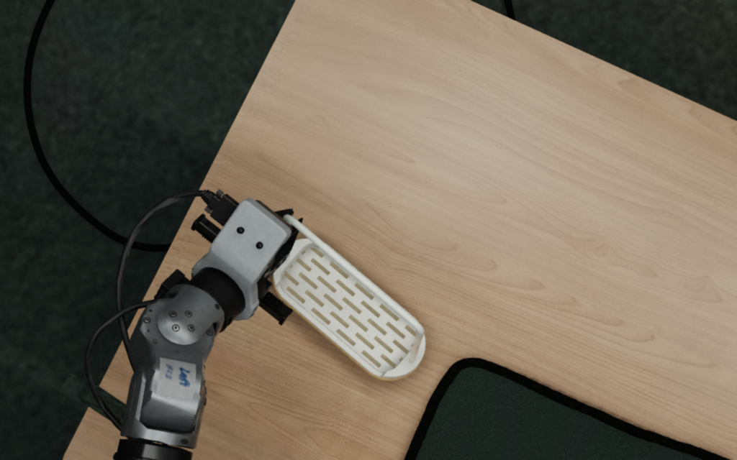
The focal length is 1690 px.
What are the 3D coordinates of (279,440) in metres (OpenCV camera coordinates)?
(-0.083, 0.198, 1.583)

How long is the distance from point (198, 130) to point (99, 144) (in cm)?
13.5

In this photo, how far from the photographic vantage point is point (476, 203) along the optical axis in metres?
1.64

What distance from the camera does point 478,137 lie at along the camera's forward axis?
1.66 meters

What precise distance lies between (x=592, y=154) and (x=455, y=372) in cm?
25.7

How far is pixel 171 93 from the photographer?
2.31 m

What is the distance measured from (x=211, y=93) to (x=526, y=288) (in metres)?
0.82

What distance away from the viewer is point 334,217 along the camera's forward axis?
163.3 centimetres

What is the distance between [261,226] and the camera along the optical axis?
4.436ft

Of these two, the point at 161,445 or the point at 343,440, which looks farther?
the point at 343,440

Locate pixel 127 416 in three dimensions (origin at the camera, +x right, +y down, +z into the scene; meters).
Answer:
(-0.187, 0.145, 1.309)

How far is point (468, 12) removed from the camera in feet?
5.53

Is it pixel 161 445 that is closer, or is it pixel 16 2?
pixel 161 445

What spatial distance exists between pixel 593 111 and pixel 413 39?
0.19 metres

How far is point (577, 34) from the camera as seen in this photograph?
7.742 feet

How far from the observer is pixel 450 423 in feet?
5.21

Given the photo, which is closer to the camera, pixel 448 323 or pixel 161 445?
pixel 161 445
